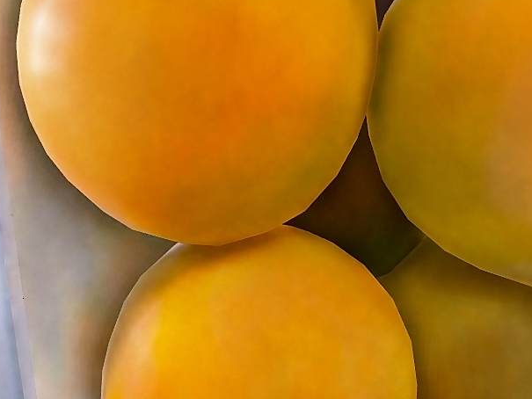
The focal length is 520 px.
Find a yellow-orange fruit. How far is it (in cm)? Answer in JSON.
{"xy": [203, 123], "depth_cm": 6.7}
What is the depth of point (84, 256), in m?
0.111
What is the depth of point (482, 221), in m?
0.072
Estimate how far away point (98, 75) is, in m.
0.068
